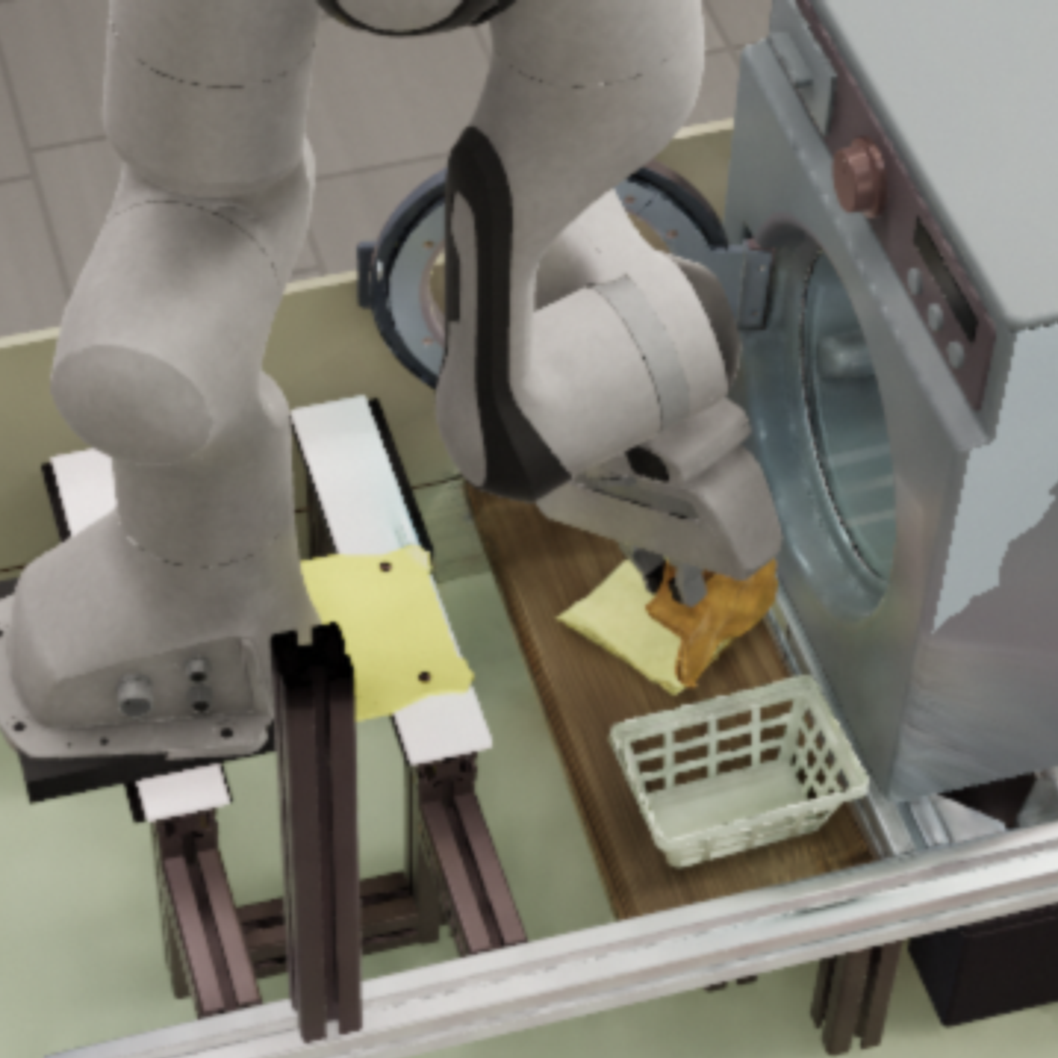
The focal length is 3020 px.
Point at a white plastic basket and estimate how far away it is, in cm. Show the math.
Position in the image: (714, 823)
Edge pixels: (637, 798), (848, 741)
Size in the image = √((848 − 637)² + (798 − 741)²) = 219 px
True size ≈ 14.9 cm
Depth = focal length × true size / size in the image = 3020 × 14.9 / 219 = 205.5 cm
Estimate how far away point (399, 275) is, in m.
2.053
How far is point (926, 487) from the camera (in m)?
1.794
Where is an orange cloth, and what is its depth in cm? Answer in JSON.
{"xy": [723, 617], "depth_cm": 196.9}
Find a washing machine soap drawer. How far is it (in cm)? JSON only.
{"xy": [800, 57], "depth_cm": 188.9}
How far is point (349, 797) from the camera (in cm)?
170.2
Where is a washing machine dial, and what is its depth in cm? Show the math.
Position in the image: (867, 198)
Edge pixels: (859, 135), (859, 211)
Size in the image = 211 − 135 = 76 px
True size ≈ 4.6 cm
Depth = focal length × true size / size in the image = 3020 × 4.6 / 76 = 182.8 cm
